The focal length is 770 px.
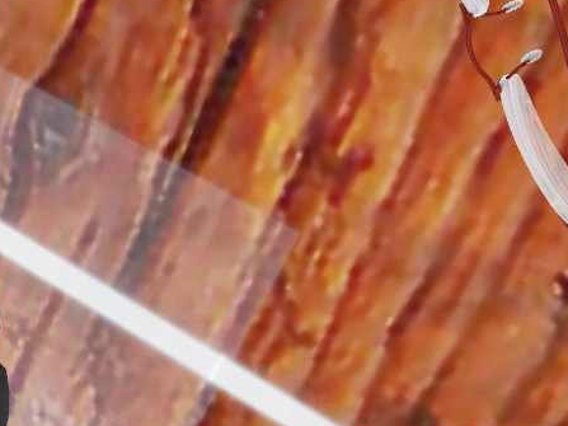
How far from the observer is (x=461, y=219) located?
24.8 centimetres

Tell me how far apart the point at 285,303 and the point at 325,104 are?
0.250 ft

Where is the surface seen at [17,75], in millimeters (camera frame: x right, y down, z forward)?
(-93, -48, 273)

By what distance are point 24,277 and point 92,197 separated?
49mm

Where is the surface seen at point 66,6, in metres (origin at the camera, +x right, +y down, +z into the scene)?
(-0.072, -0.069, 0.257)

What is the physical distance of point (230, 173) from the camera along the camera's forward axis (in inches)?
10.43

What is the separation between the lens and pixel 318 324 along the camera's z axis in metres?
0.28

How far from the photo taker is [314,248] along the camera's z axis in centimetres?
26.7

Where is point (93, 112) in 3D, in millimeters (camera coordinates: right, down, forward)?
(-66, -35, 270)

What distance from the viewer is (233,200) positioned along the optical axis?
0.881ft

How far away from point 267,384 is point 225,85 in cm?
11.6

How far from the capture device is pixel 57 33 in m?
0.26

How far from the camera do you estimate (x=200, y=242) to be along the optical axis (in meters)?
0.28

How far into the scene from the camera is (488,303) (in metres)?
0.26

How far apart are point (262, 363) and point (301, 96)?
0.345 ft

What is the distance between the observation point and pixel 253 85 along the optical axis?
25.0 cm
